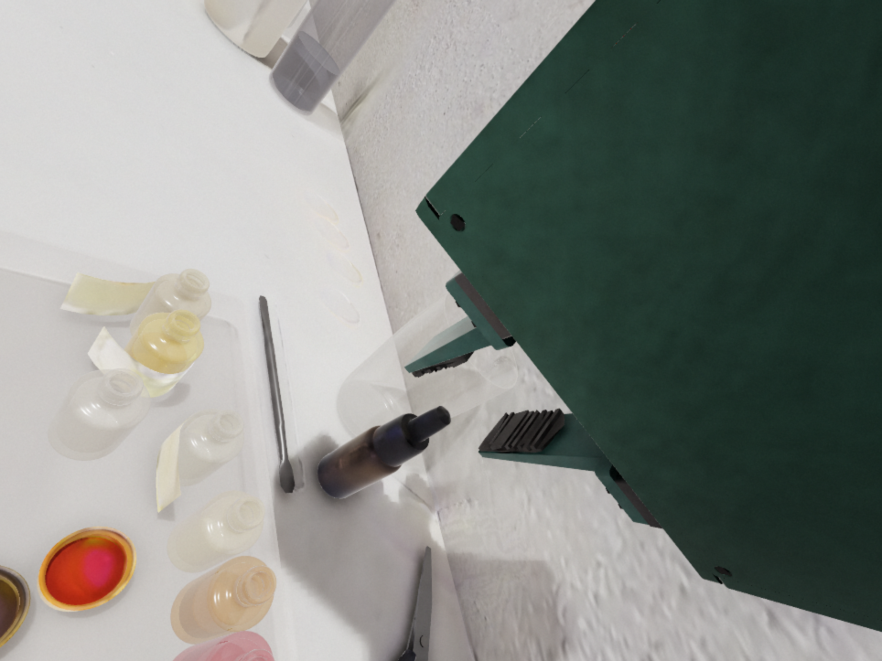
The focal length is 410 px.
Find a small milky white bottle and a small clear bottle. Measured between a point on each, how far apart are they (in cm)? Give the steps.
Small milky white bottle: at (193, 539), depth ≈ 15.6 cm
Small clear bottle: at (82, 431), depth ≈ 14.7 cm
Offset in the image plane ≈ 5.5 cm
Depth offset = 15.6 - 14.7 = 0.9 cm
Total distance = √(offset in the image plane² + depth offset²) = √(5.5² + 0.9²) = 5.6 cm
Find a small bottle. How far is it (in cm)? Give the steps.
Location: (228, 588)
Edges: (208, 571), (238, 631)
Span in the image = √((238 - 208)² + (631 - 571)²) = 67 px
Real span ≈ 2.4 cm
Depth = focal length · real span / span in the image = 410 · 2.4 / 67 = 14.7 cm
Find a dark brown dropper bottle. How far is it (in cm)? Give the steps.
Location: (333, 473)
Edges: (344, 443), (366, 486)
Span in the image = √((366 - 344)² + (486 - 443)²) = 48 px
Real span ≈ 2.8 cm
Depth = focal length · real span / span in the image = 410 · 2.8 / 48 = 23.9 cm
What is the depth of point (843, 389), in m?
0.068
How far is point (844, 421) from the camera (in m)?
0.071
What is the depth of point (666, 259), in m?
0.072
